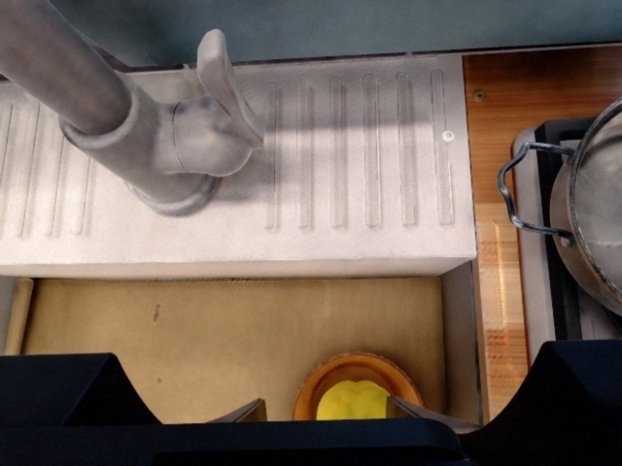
### Is it the case that the spot at (509, 79) is closer to the camera than the spot at (420, 10)? Reply YES or NO.
NO

### Distance from camera to the tap lever at (233, 133): does it exceed 8 centimetres? Reply YES or NO.
YES

### depth check: the spot at (595, 171) vs the spot at (175, 210), which is farther
spot at (175, 210)

### distance camera the spot at (325, 282)
In centimeters, please. Just the number.
31

### Compared with the spot at (295, 38), is the spot at (433, 410) farther from the camera? Reply YES or NO.
YES

### Length of the straight line joining the tap lever at (233, 133) and the spot at (325, 282)? In centimeters, please. Just the number.
16

### Between the spot at (420, 10) and the spot at (295, 38), what's the distance? In centimeters, please. Just the number.
5

